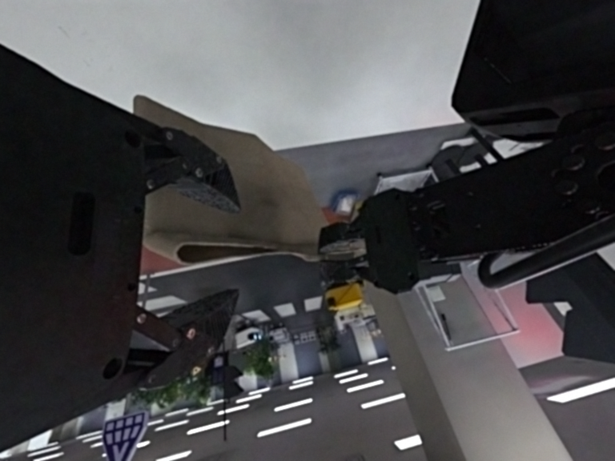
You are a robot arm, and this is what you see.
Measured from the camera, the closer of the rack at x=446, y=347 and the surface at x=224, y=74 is the surface at x=224, y=74.
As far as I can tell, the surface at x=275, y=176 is 465 millimetres from the camera.
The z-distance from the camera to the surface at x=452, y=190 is 109 millimetres.
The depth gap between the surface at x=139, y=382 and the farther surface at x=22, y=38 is 294 millimetres.
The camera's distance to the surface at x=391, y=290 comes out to 188 millimetres.
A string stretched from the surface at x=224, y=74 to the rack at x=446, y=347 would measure 2002 millimetres.
